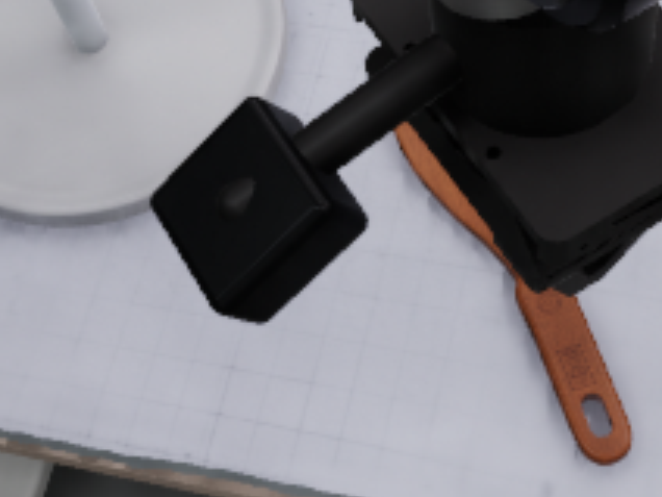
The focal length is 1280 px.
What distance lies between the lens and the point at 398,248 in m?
0.62

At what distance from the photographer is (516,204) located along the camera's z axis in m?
0.32

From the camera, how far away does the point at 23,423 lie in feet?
1.99

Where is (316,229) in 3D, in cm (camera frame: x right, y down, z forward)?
(-0.3, -0.4, 30.8)

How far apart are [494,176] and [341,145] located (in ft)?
0.13

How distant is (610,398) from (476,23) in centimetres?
30.5

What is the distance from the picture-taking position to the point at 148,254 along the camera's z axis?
63.6cm

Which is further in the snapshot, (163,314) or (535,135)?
(163,314)

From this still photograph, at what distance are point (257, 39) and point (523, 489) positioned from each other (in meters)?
0.27

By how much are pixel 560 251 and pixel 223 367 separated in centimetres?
31.1

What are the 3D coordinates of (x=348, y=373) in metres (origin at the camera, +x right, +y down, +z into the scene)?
(0.008, 0.058, 0.594)

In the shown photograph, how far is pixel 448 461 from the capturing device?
0.57 m

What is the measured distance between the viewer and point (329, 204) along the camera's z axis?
0.31 metres

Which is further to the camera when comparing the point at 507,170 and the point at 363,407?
the point at 363,407

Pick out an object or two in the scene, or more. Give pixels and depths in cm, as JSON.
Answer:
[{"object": "white hook stand", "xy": [4, 57], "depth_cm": 68.9}]

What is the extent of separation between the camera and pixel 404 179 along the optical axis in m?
0.63

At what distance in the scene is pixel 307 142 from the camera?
31.5 centimetres

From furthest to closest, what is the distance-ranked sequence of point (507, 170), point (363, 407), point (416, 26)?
point (363, 407), point (416, 26), point (507, 170)
